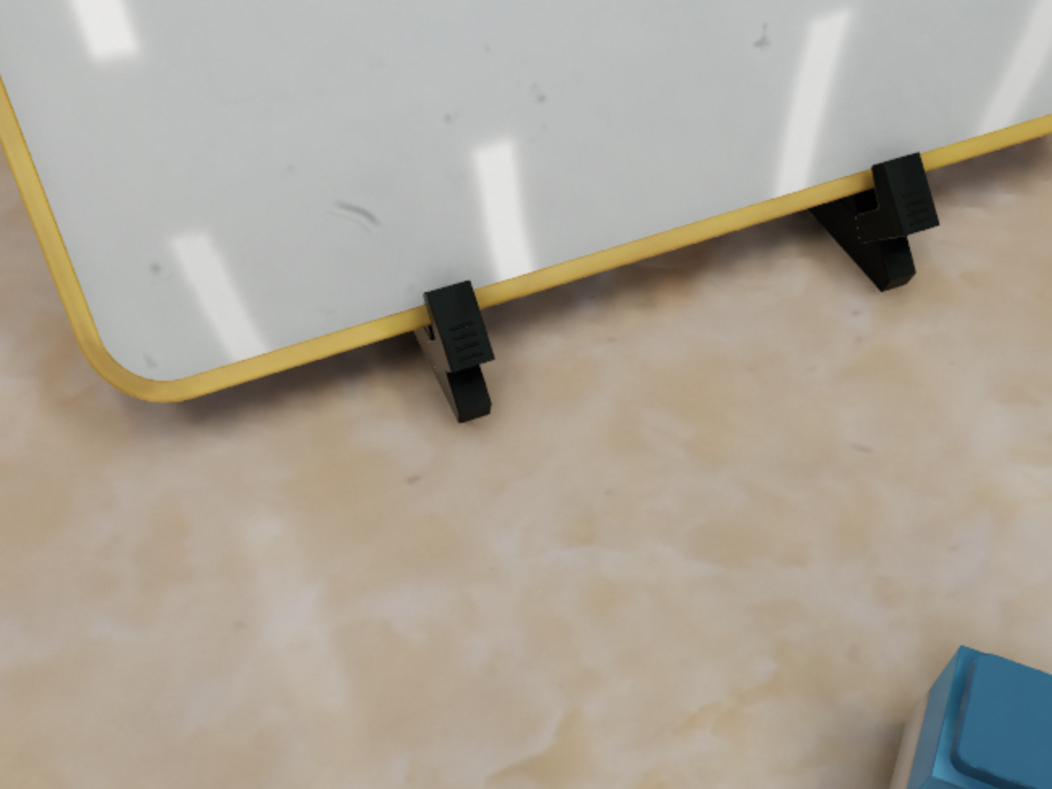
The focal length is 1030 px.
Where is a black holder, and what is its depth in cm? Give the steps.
Pixel: (855, 223)
Edges: (846, 253), (932, 196)
Size in pixels = √((932 − 846)² + (253 − 196)²) = 103 px
True size ≈ 3.5 cm
Distance from the camera = focal length × true size / size in pixels = 1030 × 3.5 / 103 = 35.0 cm
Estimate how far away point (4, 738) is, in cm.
25.5
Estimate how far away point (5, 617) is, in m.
0.275
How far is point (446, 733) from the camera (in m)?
0.252
